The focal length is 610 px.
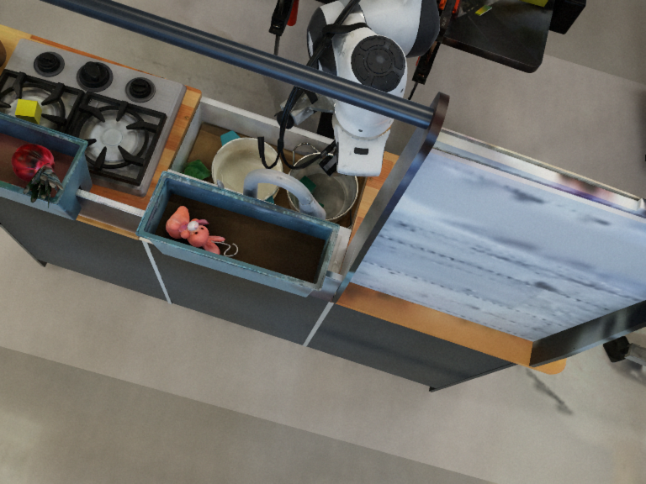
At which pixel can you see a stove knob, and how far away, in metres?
(99, 76), 1.033 metres

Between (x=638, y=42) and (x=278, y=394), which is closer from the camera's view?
(x=278, y=394)

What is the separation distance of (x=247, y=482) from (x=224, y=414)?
0.164 metres

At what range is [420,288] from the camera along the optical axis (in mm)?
929

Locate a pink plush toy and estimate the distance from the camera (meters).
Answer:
(178, 229), 0.829 meters

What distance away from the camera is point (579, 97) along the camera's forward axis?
6.257 ft

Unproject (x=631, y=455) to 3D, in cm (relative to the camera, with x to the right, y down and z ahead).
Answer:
(78.4, 54.2, 155.7)

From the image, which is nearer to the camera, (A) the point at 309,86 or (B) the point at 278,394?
(A) the point at 309,86

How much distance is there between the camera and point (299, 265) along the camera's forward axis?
0.867 m

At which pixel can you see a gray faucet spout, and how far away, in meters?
(252, 184), 0.837 meters

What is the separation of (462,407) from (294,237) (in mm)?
876

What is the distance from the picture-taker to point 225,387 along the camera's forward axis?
148.0 centimetres

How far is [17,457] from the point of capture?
137.2 cm

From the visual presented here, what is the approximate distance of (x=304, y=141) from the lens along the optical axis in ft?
3.657

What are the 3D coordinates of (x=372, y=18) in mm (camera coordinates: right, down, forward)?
(64, -291, 798)

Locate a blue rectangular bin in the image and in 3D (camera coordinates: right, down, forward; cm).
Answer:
(268, 238), at (-7.8, -0.5, 87.5)

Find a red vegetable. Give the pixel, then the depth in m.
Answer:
(32, 159), 0.819 m

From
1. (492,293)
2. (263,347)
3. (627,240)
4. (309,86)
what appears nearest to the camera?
(309,86)

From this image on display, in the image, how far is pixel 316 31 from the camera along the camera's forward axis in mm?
803

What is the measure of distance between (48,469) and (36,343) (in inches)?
11.40

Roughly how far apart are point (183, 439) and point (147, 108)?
2.610ft

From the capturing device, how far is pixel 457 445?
150.8 centimetres
